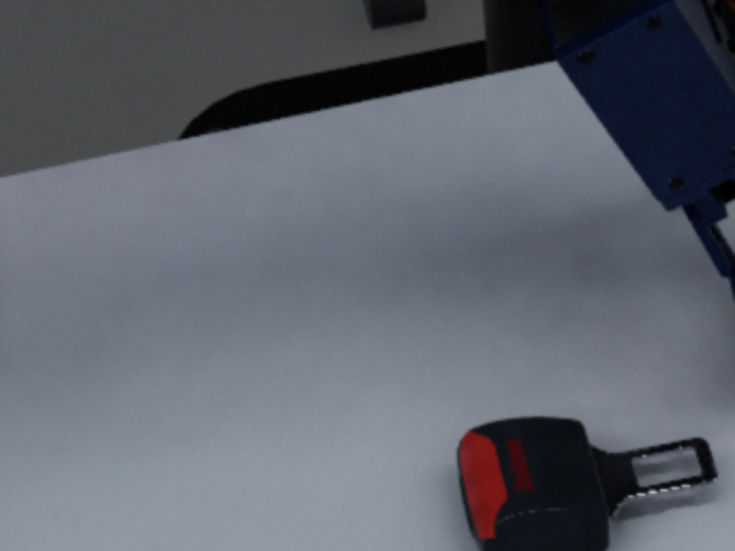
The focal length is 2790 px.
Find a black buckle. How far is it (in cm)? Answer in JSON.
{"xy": [511, 517], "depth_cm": 93.4}
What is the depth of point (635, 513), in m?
0.972
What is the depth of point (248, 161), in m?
1.092
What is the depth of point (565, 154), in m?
1.092
